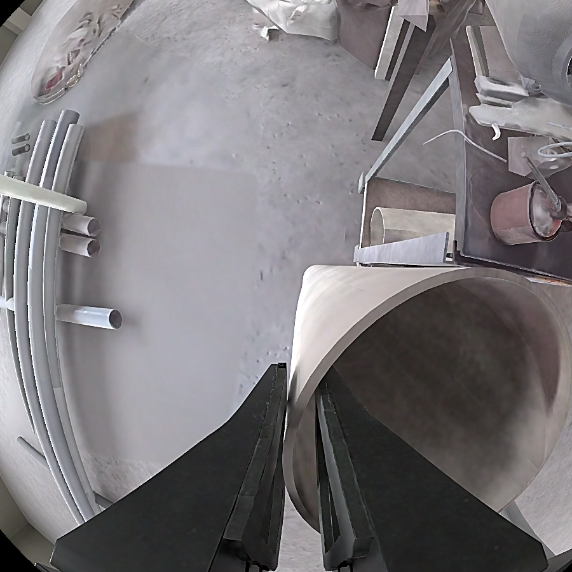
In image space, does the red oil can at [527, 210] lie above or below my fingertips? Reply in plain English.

The red oil can at [527, 210] appears above the fingertips in the picture.

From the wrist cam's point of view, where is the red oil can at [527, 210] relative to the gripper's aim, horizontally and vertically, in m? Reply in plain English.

Lining the jaws up with the red oil can at [527, 210] requires a translation of 0.253 meters right and 0.041 meters up.

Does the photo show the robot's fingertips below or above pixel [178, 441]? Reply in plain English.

In the photo, the robot's fingertips are above pixel [178, 441].

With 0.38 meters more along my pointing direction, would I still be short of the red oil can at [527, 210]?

no

